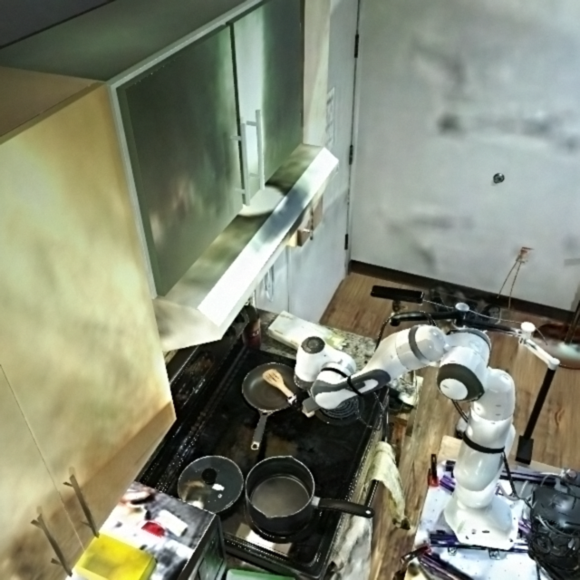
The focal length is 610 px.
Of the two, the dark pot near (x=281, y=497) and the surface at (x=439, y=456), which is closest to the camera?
dark pot near (x=281, y=497)
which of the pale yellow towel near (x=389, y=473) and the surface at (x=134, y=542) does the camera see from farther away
pale yellow towel near (x=389, y=473)
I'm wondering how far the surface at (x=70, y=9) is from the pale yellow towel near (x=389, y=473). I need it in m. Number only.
1.62
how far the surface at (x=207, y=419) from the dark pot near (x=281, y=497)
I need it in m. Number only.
0.41
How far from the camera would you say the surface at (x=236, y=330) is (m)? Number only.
2.22
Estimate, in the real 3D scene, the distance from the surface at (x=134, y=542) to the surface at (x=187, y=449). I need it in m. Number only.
0.50
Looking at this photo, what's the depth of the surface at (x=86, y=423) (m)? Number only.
1.11
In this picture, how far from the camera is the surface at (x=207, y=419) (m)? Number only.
2.13
